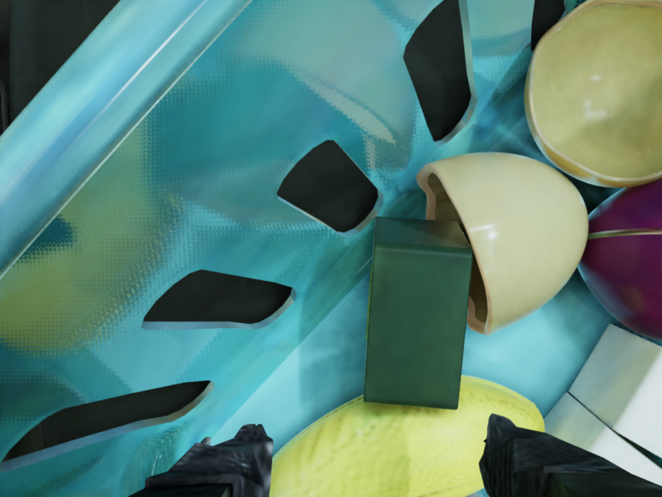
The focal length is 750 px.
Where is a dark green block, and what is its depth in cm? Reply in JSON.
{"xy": [419, 339], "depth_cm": 16.3}
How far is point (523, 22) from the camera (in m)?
0.161
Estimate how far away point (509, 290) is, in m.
0.161
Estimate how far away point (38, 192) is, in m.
0.074
